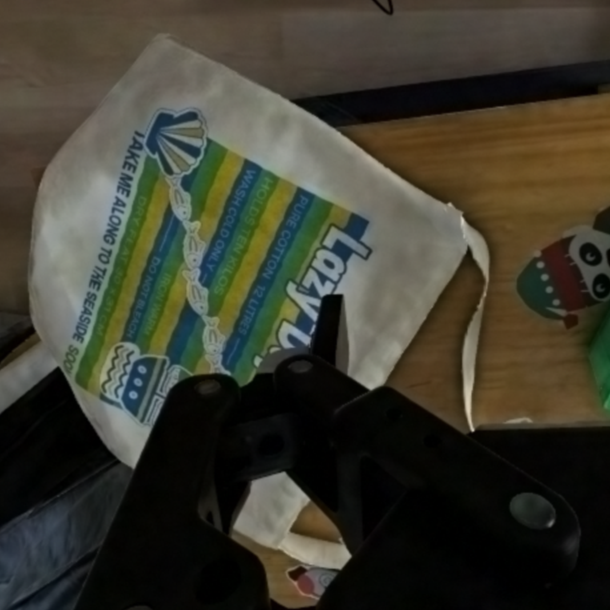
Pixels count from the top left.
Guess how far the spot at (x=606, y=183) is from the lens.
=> About 303 mm from the camera.
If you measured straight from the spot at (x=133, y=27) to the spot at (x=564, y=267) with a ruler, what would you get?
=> Around 1302 mm.
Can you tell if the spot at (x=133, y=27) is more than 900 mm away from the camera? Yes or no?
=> yes
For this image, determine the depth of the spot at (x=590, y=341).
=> It's about 353 mm away.
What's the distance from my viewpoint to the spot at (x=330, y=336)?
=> It's 130 mm away.
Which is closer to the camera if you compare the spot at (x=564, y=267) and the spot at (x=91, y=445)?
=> the spot at (x=564, y=267)
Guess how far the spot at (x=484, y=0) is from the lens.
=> The spot at (x=484, y=0) sits about 1039 mm away.
